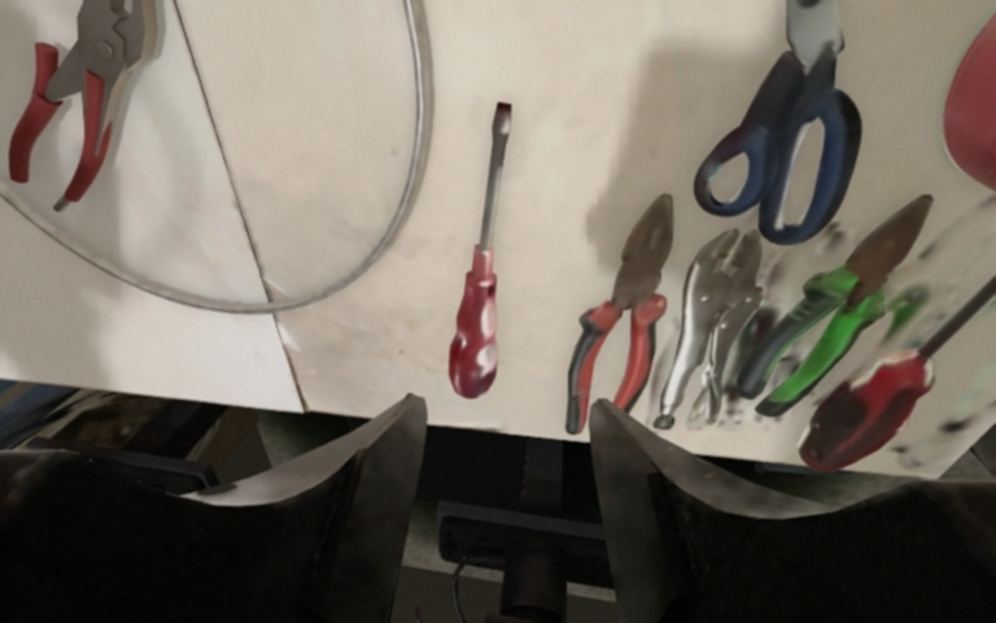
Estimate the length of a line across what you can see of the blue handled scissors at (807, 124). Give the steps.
Real span ≈ 6.0 cm
Edges: (754, 97), (858, 151)
Span in the image = sqrt((858 - 754)^2 + (151 - 97)^2) = 117 px
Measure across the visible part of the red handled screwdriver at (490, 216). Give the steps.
Real span ≈ 19.6 cm
Edges: (468, 398), (505, 102)
Span in the image = sqrt((505 - 468)^2 + (398 - 102)^2) = 298 px
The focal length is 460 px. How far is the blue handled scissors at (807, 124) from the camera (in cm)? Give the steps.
Depth = focal length * real span / span in the image = 460 * 6.0 / 117 = 23.6 cm
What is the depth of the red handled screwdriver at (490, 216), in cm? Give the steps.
Depth = focal length * real span / span in the image = 460 * 19.6 / 298 = 30.3 cm
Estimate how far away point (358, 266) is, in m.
0.319
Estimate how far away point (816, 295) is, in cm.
27.7
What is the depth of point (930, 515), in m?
0.030
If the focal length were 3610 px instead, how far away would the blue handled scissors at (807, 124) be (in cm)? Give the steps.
Depth = focal length * real span / span in the image = 3610 * 6.0 / 117 = 185.1 cm
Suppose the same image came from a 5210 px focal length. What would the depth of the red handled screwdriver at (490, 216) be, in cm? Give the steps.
Depth = focal length * real span / span in the image = 5210 * 19.6 / 298 = 342.7 cm
